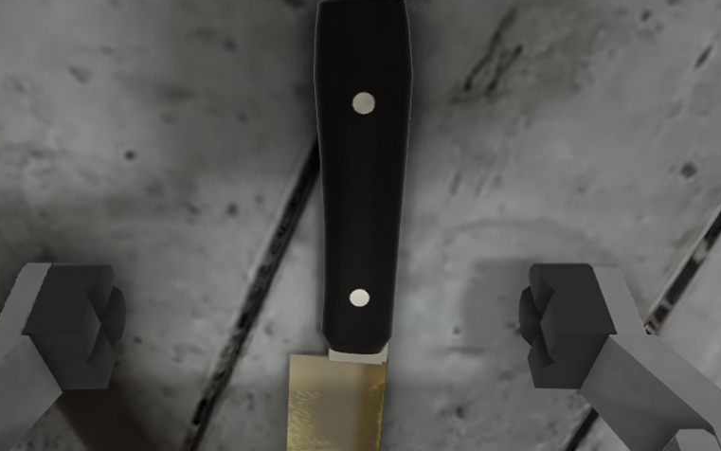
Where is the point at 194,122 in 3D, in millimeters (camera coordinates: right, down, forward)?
(-34, -21, 129)

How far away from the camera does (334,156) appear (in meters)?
0.120

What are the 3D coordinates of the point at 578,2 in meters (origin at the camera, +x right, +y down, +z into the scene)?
(0.042, -0.043, 0.124)

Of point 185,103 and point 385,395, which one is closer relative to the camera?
point 185,103

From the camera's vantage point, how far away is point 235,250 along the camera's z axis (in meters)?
0.138

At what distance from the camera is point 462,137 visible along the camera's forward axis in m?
0.132

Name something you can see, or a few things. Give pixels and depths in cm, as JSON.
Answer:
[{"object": "kitchen knife", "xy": [324, 409], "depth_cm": 14.7}]

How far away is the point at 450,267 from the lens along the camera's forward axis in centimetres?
14.2

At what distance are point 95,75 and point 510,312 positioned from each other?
0.102m

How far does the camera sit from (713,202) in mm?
139

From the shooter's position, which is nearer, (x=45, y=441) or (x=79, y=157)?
(x=79, y=157)

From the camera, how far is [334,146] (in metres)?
0.119

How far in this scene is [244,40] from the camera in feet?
0.407

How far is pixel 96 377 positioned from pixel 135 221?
3.7 cm

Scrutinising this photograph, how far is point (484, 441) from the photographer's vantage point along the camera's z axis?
6.20 inches

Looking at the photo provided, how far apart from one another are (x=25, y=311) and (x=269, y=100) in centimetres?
6.0

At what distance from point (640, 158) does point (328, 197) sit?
6.7 cm
